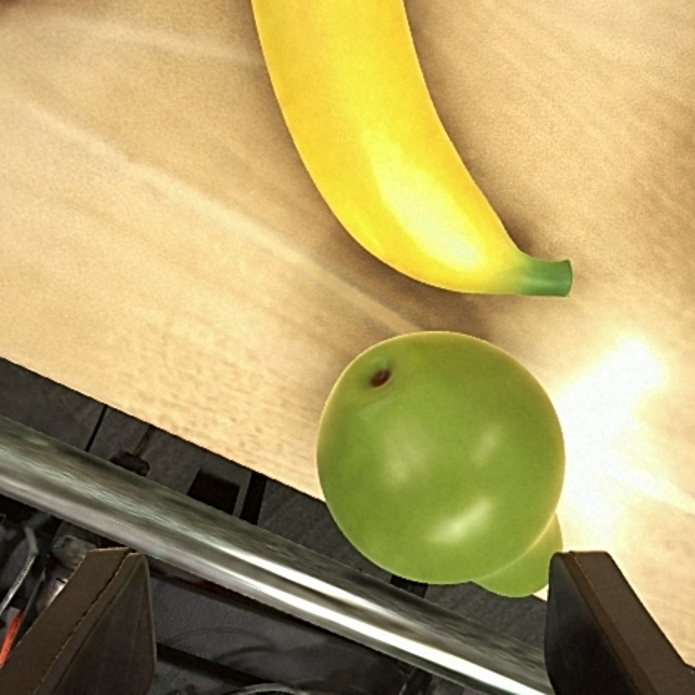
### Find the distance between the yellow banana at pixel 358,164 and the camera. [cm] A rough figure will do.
Approximately 15 cm.

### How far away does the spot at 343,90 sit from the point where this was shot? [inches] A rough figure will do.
The spot at 343,90 sits about 5 in away.

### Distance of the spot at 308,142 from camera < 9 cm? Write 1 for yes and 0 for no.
0

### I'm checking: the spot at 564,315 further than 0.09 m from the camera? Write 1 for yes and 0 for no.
1

